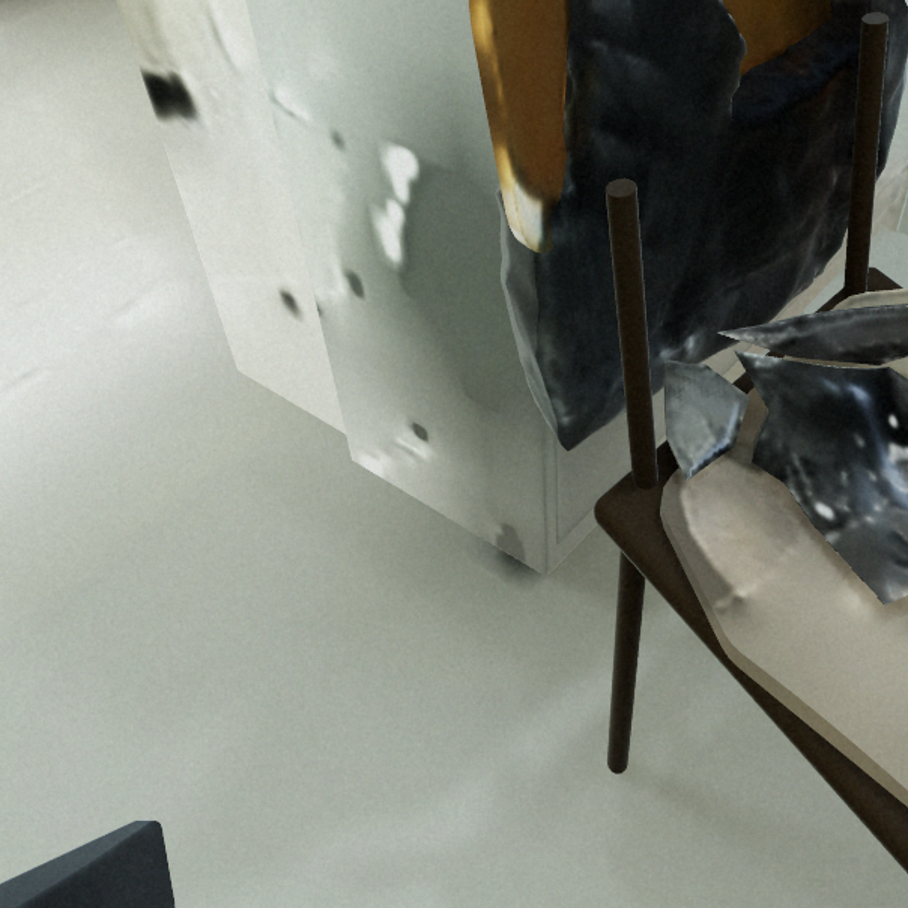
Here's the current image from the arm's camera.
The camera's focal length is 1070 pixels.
The grey flat fragment measures 58 mm across.
Relative to the camera, the black plastic bag at pixel (889, 448) sits at a depth of 743 mm.
